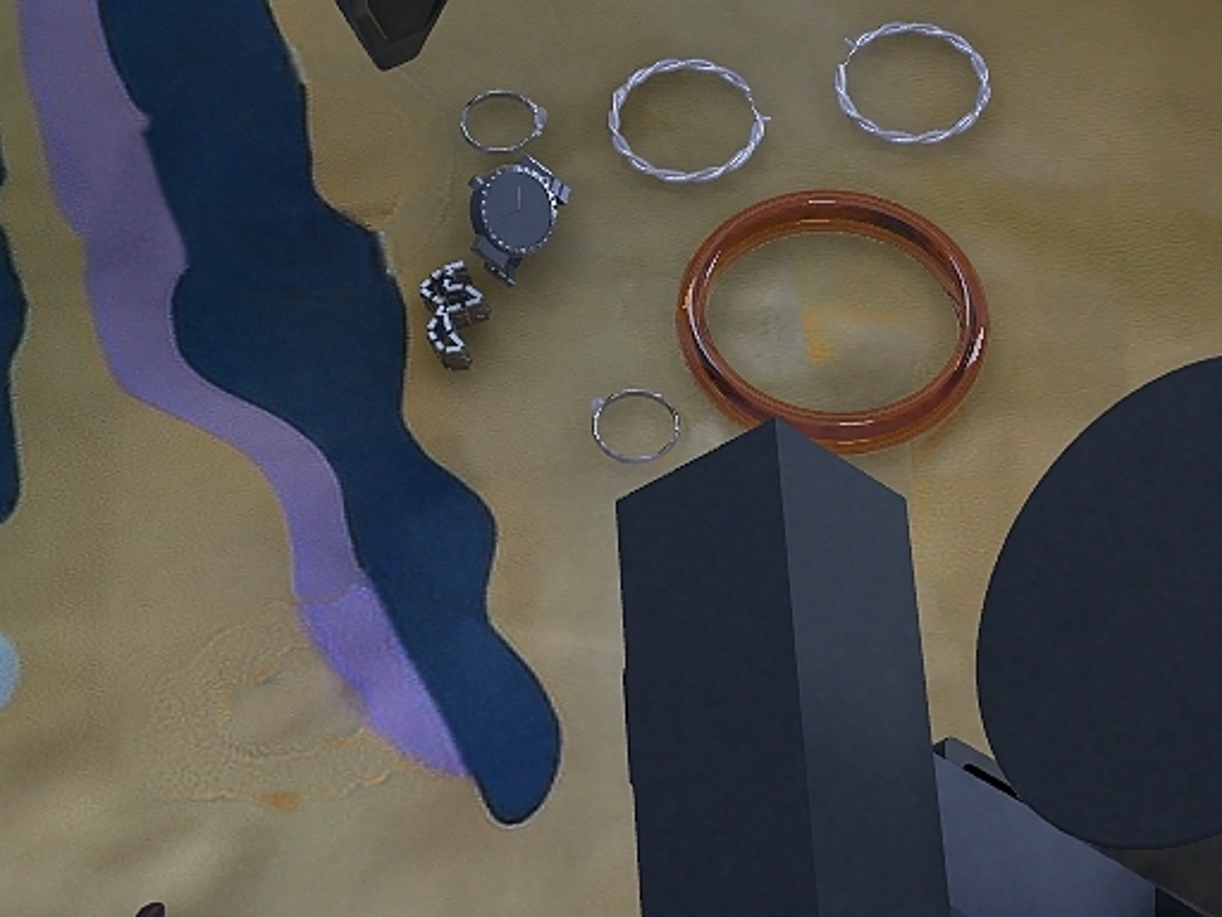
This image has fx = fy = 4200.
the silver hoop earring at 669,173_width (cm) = 3.9
